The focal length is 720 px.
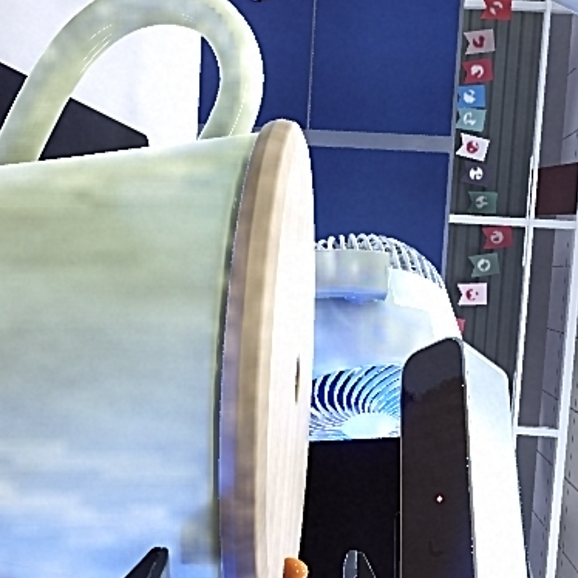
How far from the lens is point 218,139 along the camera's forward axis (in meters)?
0.133

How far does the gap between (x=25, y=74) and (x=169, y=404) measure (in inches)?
13.37

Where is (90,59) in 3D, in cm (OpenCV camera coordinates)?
(-4.3, -5.0, 16.1)

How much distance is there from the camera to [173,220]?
0.366ft

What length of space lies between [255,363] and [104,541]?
0.038 metres

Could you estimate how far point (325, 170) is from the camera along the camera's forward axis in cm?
173.8

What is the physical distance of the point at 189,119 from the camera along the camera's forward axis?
76.0 cm

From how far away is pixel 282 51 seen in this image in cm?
173.9

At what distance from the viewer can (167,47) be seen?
2.186 feet

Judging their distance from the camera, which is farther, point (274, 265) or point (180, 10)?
point (180, 10)

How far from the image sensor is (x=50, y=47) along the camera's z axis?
6.23 inches

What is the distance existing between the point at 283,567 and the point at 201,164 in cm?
7.4

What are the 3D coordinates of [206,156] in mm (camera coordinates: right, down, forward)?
(-14, -22, 124)

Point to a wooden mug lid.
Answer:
(274, 377)

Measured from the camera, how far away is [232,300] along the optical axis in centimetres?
10.0

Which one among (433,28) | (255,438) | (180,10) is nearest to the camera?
(255,438)

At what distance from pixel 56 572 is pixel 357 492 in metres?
0.107

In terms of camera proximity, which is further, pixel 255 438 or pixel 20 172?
pixel 20 172
